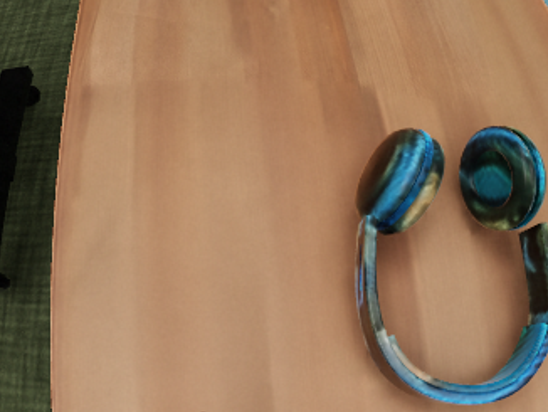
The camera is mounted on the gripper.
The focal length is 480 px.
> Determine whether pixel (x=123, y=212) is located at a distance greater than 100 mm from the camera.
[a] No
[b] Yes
b
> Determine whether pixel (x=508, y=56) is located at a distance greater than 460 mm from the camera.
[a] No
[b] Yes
a
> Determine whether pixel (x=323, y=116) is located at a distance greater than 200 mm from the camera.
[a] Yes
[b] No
a
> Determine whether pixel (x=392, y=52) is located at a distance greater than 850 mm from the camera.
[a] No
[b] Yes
a
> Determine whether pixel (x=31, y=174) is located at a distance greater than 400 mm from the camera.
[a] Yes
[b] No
a
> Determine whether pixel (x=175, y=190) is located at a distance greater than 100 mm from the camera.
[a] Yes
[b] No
a
